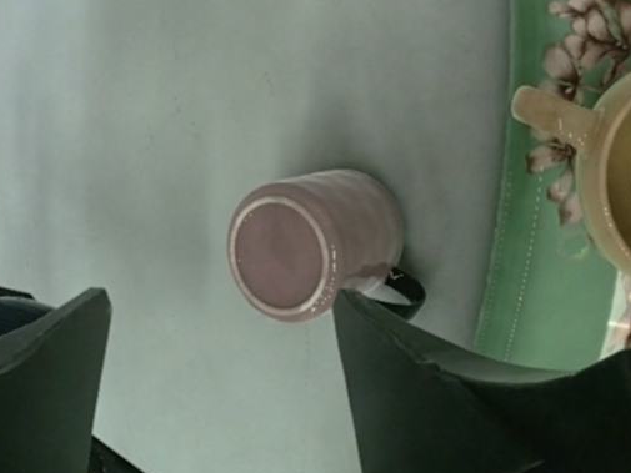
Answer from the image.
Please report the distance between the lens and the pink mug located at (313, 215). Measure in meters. 0.256 m
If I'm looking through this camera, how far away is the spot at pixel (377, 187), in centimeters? 31.7 cm
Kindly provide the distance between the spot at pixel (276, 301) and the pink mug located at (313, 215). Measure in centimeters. 6.0 cm
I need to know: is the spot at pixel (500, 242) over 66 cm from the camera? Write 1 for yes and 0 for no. 0
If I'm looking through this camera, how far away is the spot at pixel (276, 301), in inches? 11.0 in
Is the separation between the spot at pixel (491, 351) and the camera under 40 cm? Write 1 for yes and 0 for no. 1
